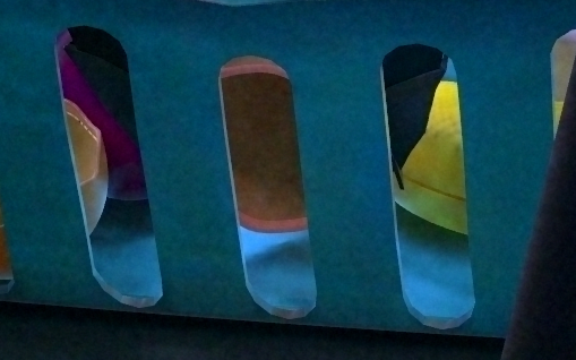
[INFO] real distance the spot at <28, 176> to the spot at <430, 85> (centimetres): 8
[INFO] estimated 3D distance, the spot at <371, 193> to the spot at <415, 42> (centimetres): 4
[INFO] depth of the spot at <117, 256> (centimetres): 71
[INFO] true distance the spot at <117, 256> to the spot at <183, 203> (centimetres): 5
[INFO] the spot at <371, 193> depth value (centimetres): 65
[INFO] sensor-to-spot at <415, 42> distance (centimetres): 62
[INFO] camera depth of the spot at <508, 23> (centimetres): 62
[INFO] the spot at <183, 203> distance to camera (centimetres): 66
